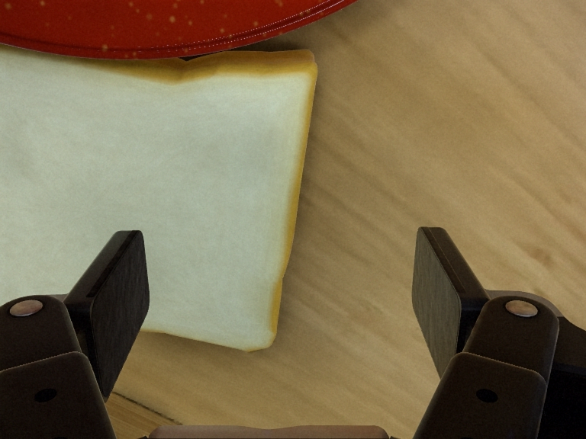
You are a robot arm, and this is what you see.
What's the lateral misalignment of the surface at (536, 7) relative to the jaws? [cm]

In the left-right direction, the surface at (536, 7) is displaced from the claw by 7.8 centimeters right.

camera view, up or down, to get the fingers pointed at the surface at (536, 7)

To point straight at the surface at (536, 7), the robot's hand shifts in its camera picture up.

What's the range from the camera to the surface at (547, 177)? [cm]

The camera is separated from the surface at (547, 177) by 20.1 centimeters.

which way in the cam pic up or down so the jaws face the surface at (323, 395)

For pointing at the surface at (323, 395), the required shift in the wrist image is down.

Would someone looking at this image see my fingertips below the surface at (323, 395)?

No.

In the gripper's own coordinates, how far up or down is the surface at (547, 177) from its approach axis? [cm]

From the hand camera's perspective, the surface at (547, 177) is offset from the gripper centerline by 0.1 centimeters up.

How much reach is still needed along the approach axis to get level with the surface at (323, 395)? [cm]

The surface at (323, 395) lies ahead of the gripper tips, along the gripper axis, by 7.5 centimeters.

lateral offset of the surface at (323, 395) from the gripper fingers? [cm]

Laterally, the surface at (323, 395) lies away from the gripper tips by 1.7 centimeters right.

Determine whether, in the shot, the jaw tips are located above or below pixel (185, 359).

In the shot, the jaw tips are above pixel (185, 359).

